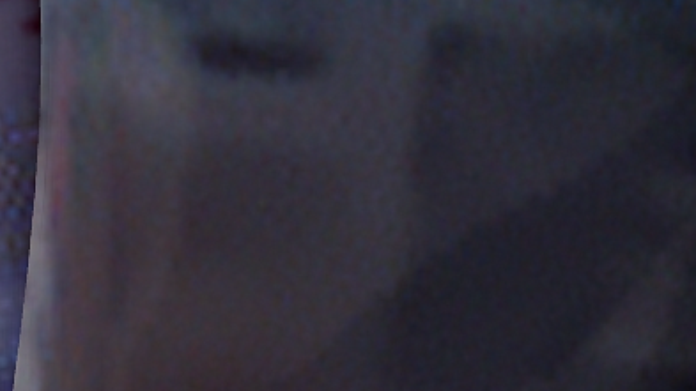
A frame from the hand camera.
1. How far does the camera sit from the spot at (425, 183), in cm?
13 cm
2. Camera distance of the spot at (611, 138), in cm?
13 cm
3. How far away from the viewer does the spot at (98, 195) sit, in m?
0.13 m
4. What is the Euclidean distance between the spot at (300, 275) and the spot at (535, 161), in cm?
2 cm
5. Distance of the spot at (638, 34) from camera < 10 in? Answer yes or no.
Yes
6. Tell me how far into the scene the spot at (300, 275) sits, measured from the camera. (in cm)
13 cm
